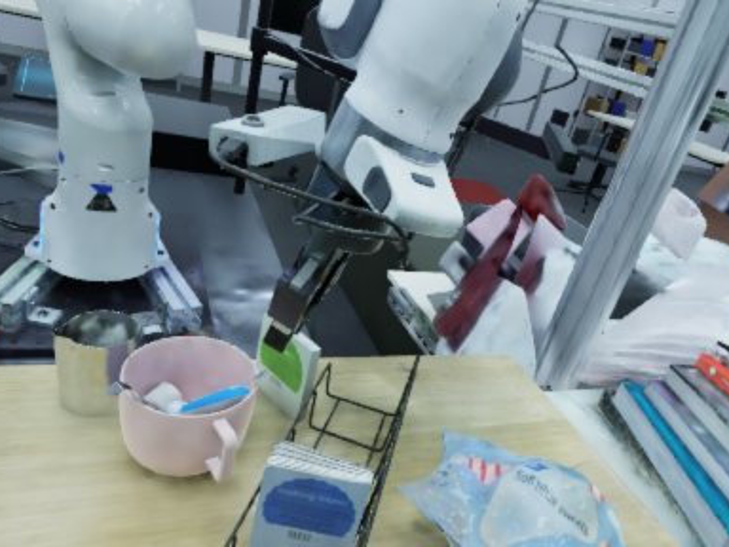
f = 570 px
Question: distance point 502,527 and point 67,407
[centimeters] Just the number.
Answer: 44.5

Question: Which is closest to the camera between point 204,128 and point 67,407?
Answer: point 67,407

Question: Point 48,297 is how far from the camera (centimeters)? Just the number.
Answer: 81.8

Question: Kindly provide the distance between point 97,344 and point 204,128. [centimeters] Just the number.
Answer: 94.3

Question: What is the depth value of point 234,137 (centimeters)? Just the number.
Answer: 38.4

Question: What's the depth of point 373,335 in this frame (centimeters)? Just the number.
Answer: 223.3

Question: Estimate the camera's range to point 97,344. [centimeters] Just the number.
Answer: 63.6

